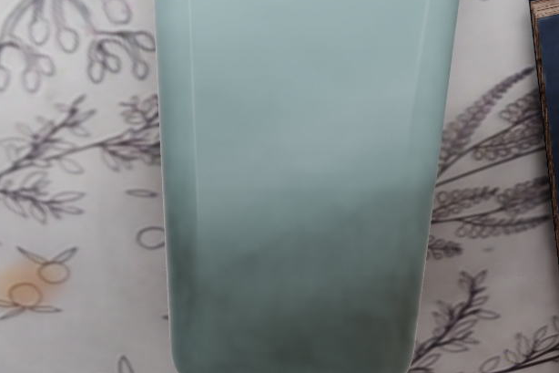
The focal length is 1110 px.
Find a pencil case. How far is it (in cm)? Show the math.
Location: (316, 233)
Edge pixels: (161, 153), (439, 153)
Span in the image = 439 - 161 = 278 px
Real span: about 4.1 cm
Depth = focal length * real span / span in the image = 1110 * 4.1 / 278 = 16.4 cm
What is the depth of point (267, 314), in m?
0.181
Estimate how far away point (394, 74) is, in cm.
15.4
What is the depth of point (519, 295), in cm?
23.5
